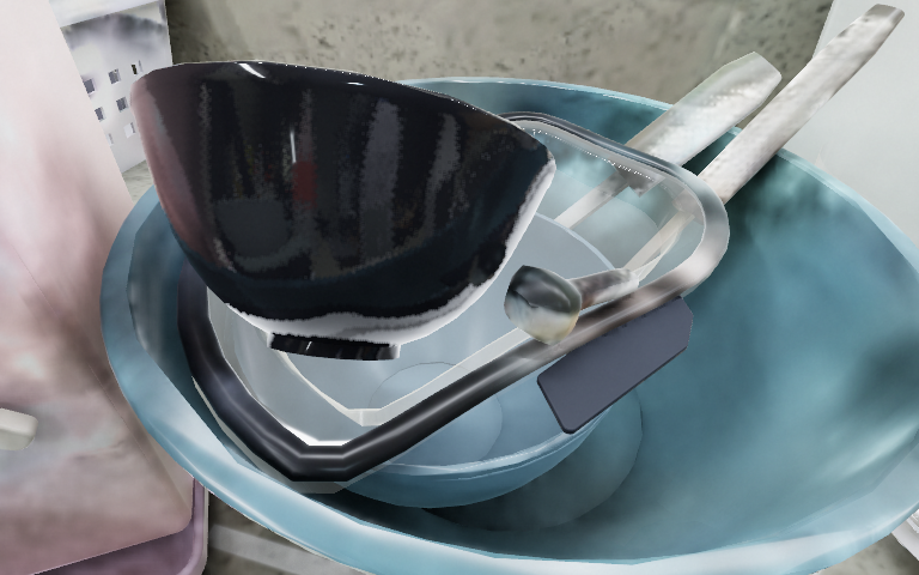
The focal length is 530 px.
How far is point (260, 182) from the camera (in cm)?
10.1
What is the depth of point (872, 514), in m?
0.099
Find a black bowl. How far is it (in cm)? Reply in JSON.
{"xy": [423, 186], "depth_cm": 10.5}
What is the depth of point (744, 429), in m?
0.196
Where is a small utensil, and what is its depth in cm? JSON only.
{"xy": [557, 313], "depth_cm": 13.6}
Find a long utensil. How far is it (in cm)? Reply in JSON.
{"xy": [864, 36], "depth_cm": 21.6}
